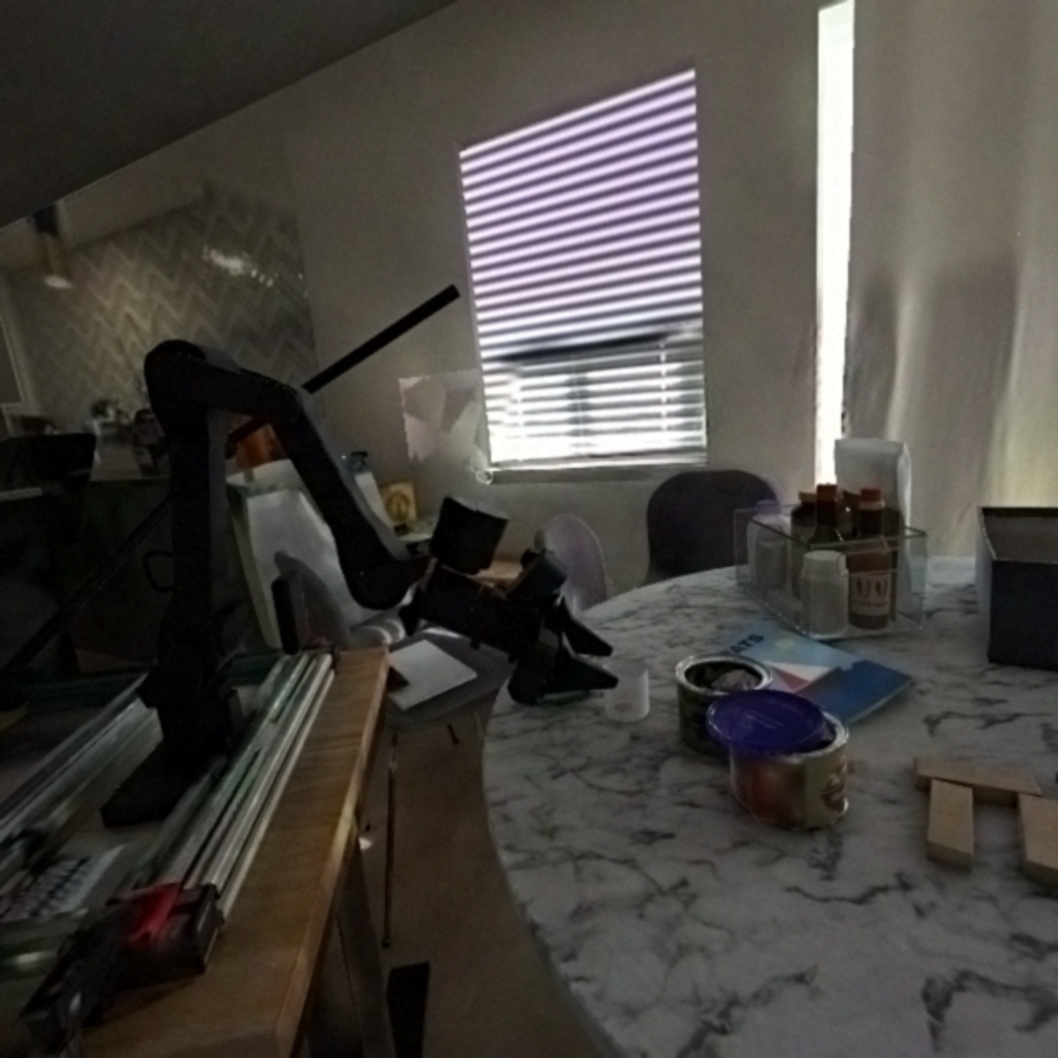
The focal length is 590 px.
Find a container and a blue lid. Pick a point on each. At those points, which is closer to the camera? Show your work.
Container: at (812, 599), depth ≈ 72.3 cm
Blue lid: at (787, 729), depth ≈ 44.2 cm
Compare the depths: 44.2 < 72.3
Answer: blue lid
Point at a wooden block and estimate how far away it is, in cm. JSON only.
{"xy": [956, 830], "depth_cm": 39.9}
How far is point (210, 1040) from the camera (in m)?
0.349
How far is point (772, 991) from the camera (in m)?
0.321
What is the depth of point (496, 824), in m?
0.470
